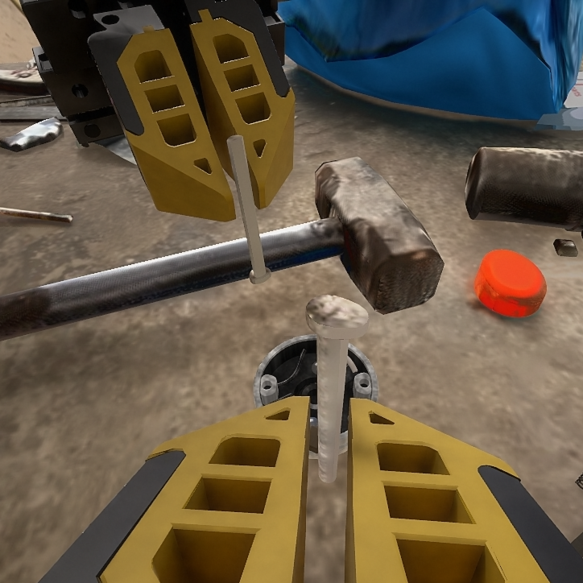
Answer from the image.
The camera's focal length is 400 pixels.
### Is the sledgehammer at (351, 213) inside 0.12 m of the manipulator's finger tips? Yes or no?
no

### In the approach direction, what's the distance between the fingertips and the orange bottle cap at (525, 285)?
Roughly 0.143 m.

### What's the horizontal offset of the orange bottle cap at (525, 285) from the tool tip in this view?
0.110 m to the right.

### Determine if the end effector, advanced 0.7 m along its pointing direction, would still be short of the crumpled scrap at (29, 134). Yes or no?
no

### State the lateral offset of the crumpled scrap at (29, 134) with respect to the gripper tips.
0.297 m to the left or so.

